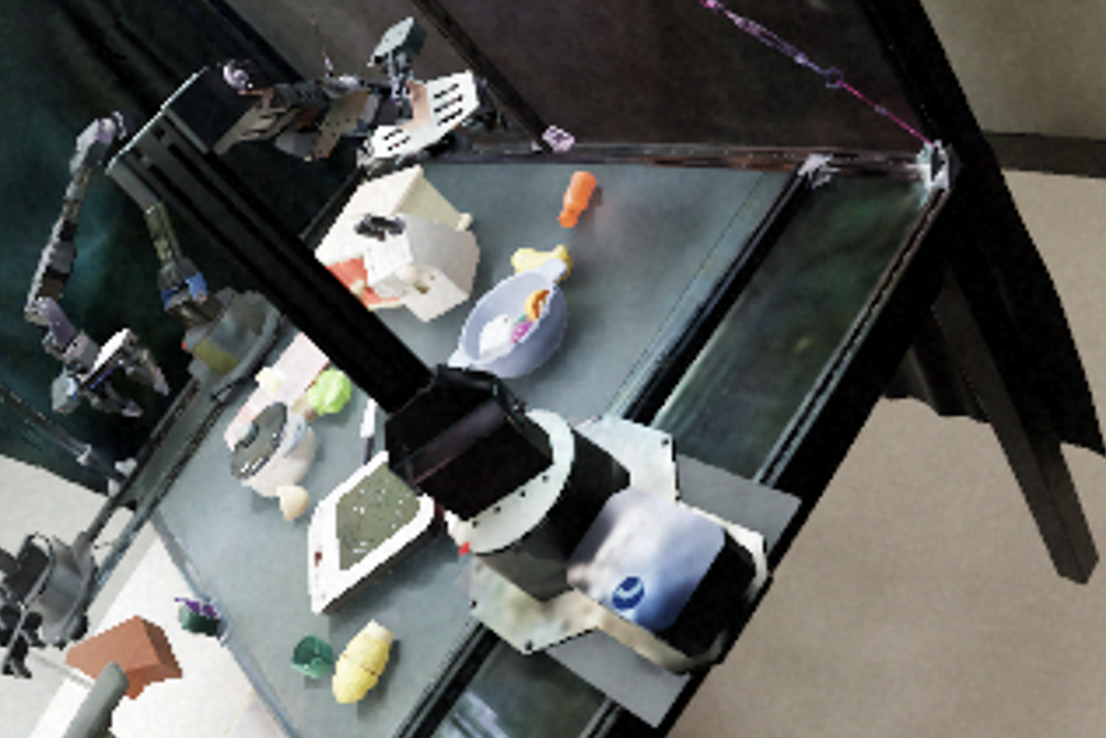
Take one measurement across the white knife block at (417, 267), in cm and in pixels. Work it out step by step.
Real size: about 13.5 cm
Edge pixels: (364, 254), (471, 281)
Size in pixels = sqrt((471 - 364)^2 + (281 - 254)^2) = 110 px
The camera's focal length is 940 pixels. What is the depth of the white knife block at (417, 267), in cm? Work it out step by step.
Depth = focal length * real size / size in pixels = 940 * 13.5 / 110 = 115.4 cm
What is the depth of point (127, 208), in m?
1.49
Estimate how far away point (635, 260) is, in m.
0.97
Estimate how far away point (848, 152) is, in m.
0.83
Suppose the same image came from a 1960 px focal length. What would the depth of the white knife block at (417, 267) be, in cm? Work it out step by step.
Depth = focal length * real size / size in pixels = 1960 * 13.5 / 110 = 240.5 cm
